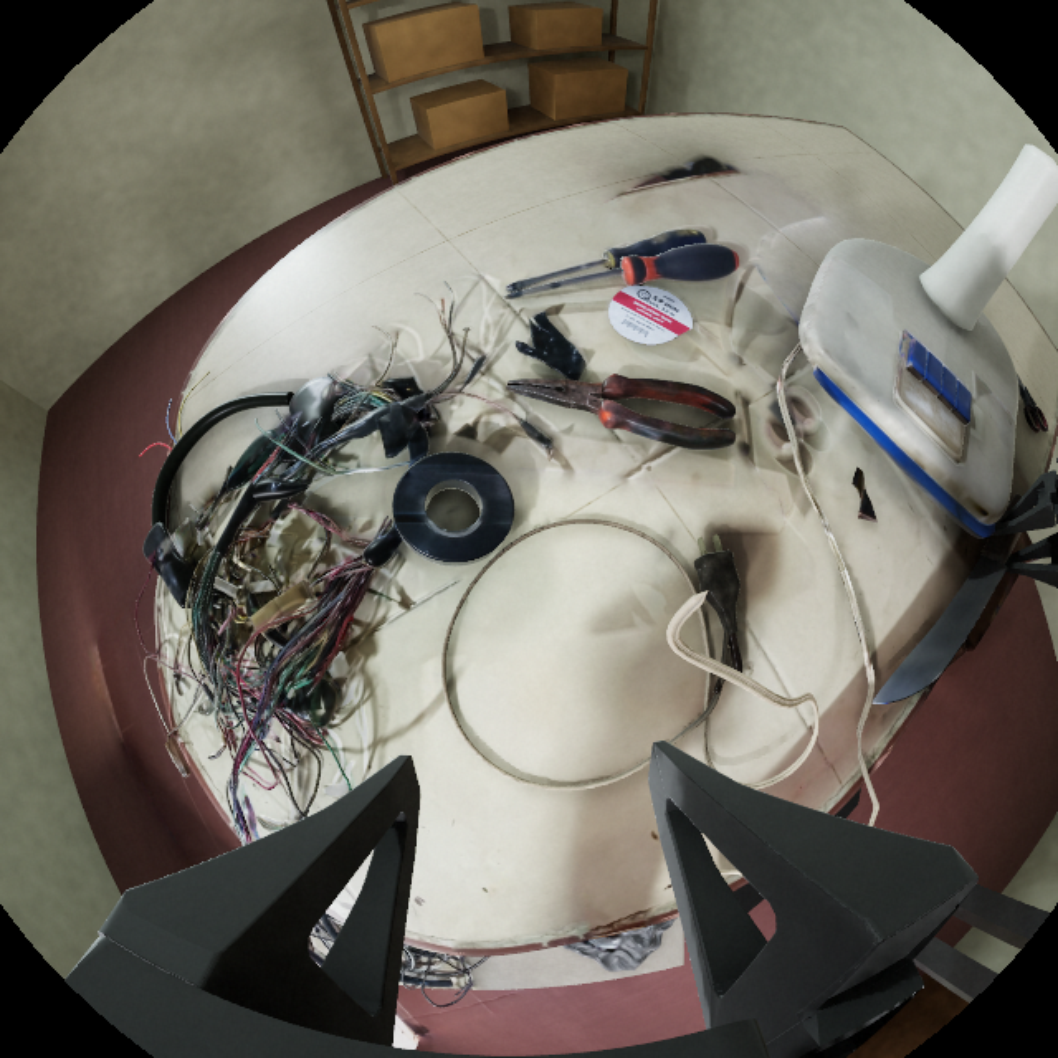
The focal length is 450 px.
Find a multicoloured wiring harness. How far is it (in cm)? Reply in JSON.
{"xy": [309, 425], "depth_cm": 29.2}
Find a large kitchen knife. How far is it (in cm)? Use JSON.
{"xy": [919, 660], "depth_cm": 22.8}
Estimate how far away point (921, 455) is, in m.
0.24
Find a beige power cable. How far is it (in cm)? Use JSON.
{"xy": [700, 662], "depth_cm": 15.1}
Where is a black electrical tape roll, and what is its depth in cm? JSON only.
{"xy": [493, 528], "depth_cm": 26.9}
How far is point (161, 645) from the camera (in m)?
0.27
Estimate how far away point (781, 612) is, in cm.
26.5
